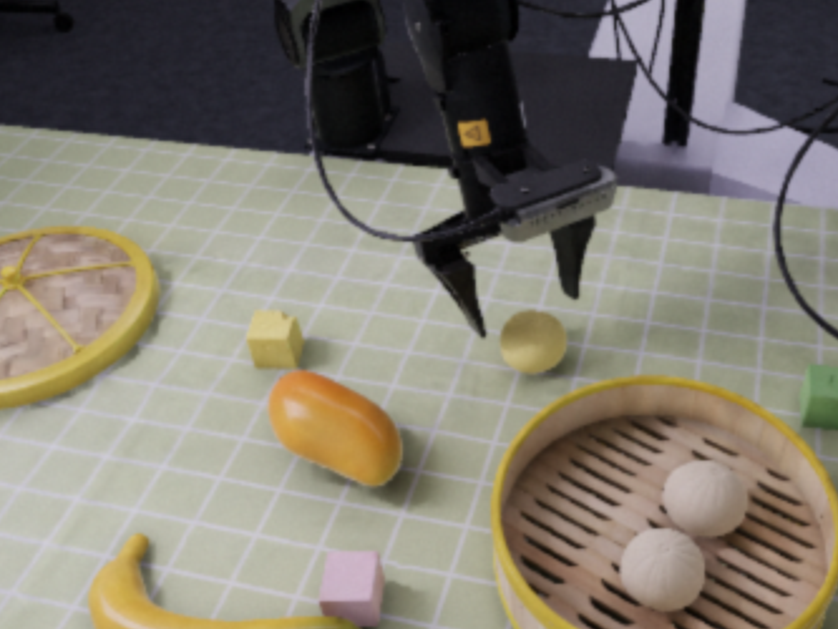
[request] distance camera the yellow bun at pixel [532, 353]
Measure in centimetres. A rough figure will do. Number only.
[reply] 71
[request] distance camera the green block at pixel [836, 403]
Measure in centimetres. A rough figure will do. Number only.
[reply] 67
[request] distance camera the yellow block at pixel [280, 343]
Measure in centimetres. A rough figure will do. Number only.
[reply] 73
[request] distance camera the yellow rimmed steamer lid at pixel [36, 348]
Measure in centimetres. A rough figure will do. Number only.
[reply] 74
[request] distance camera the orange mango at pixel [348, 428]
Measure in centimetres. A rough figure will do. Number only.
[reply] 63
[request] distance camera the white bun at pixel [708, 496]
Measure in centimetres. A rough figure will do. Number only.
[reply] 57
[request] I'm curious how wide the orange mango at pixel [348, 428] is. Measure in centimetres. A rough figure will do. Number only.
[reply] 6
